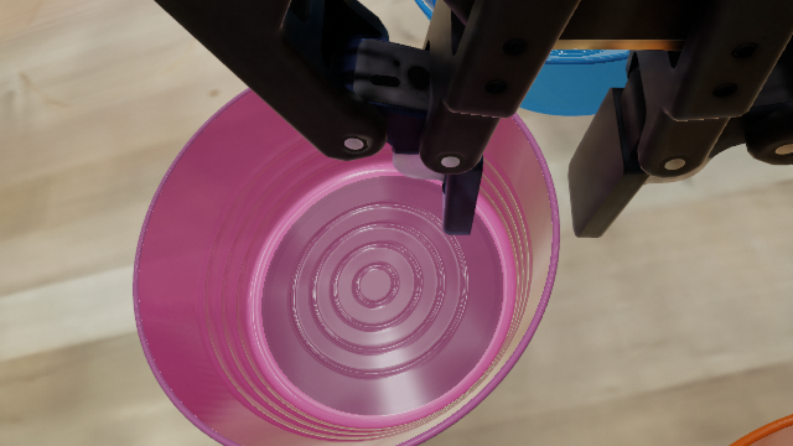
[request] Quick one: in the hand's frame, is the point at (497,404) up or down from the tool line, and how far? (in cm) Tell me briefly.
[reply] Looks like 4.5 cm down.
[request] The gripper needs to line up with the point at (776,202); what side-to-side move does that take? (in cm) Tell me briefly.
[reply] From here, 8.4 cm right.
[request] How much farther forward along the gripper's pointing direction is the point at (776,202) than the fingertips? (in cm) Tell me briefly.
[reply] Estimated 2.4 cm.
[request] Distance of the point at (775,321) from the gripper fingertips? (in cm) Tell me briefly.
[reply] Around 8.4 cm to the point at (775,321).
[request] How much further along its pointing direction must the tool tip go to reach the level of the point at (497,404)? (in cm) Tell me briefly.
[reply] 4.4 cm along the approach axis.
